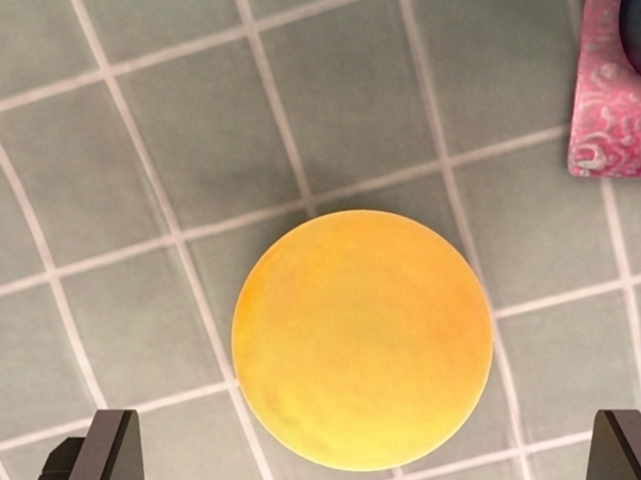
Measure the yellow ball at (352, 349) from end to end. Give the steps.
True size ≈ 5.9 cm
Edge pixels: (270, 432), (454, 248)
Size in the image = √((454 − 270)² + (432 − 248)²) = 260 px
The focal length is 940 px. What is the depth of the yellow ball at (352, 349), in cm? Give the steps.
Depth = focal length × true size / size in the image = 940 × 5.9 / 260 = 21.3 cm
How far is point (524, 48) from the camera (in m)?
0.229
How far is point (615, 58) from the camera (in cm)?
22.7
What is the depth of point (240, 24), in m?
0.228
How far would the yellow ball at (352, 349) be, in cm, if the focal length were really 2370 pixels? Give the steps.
Depth = focal length × true size / size in the image = 2370 × 5.9 / 260 = 53.8 cm
